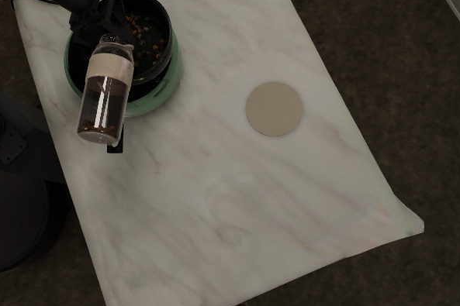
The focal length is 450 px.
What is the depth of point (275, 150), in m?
0.992
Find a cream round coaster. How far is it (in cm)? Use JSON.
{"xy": [278, 116], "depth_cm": 100.3}
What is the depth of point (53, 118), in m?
1.079
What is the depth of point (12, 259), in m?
1.528
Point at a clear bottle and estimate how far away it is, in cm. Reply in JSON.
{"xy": [102, 78], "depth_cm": 78.4}
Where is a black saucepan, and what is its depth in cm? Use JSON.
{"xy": [133, 1], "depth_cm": 96.8}
